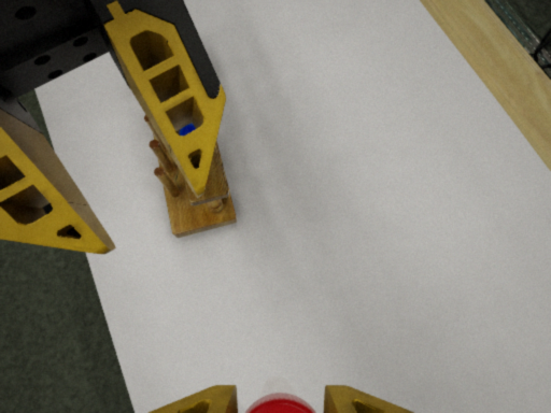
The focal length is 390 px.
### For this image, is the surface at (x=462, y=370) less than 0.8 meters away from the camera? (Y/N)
Y.

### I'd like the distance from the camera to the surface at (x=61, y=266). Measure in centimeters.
100.7 centimeters.

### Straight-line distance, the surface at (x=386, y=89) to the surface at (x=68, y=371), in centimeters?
94.2 centimeters.

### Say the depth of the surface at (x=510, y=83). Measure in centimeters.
49.8 centimeters.

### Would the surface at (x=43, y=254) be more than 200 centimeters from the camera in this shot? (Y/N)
N.

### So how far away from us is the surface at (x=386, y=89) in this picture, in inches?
18.6 inches.

